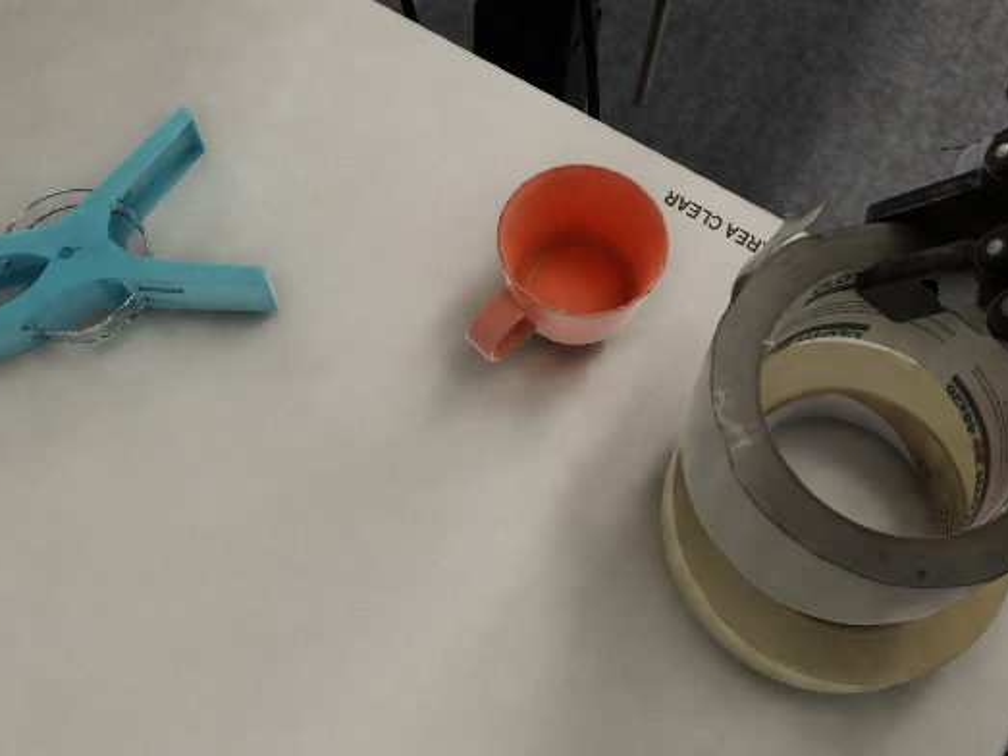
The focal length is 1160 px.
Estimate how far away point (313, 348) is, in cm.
41.6
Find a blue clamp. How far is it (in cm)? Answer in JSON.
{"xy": [89, 261], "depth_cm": 39.7}
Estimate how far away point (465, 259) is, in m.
0.43
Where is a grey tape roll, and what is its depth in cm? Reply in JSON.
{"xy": [717, 442], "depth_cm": 30.1}
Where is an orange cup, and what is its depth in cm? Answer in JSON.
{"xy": [590, 272], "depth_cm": 43.1}
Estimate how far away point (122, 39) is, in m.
0.46
